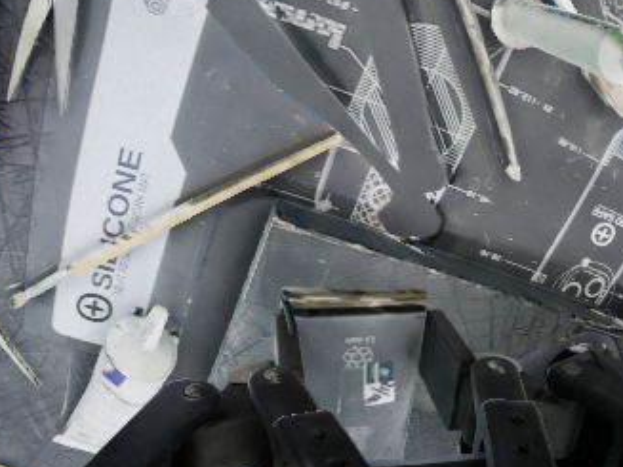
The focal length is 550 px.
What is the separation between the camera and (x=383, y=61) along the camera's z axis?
0.739ft

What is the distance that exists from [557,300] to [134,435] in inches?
9.68

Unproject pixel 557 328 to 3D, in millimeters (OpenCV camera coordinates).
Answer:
(131, 48, 269)

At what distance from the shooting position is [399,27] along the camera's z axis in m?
0.218

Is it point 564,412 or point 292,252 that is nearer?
point 564,412

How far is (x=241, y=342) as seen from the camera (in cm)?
25.8

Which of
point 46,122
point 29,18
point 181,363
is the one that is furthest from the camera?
point 181,363

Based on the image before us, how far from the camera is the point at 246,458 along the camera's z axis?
0.385ft

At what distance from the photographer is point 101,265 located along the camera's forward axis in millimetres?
263

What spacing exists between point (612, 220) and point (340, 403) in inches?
7.60

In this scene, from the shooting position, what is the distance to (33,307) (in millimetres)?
272

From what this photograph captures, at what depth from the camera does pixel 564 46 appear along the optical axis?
0.538 feet

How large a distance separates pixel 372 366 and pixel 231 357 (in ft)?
0.371

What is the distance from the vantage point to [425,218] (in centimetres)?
26.3

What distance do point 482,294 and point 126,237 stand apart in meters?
0.171

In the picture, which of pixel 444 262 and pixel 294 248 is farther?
pixel 444 262

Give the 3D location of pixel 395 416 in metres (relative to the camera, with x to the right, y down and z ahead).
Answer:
(0.029, 0.063, 0.181)
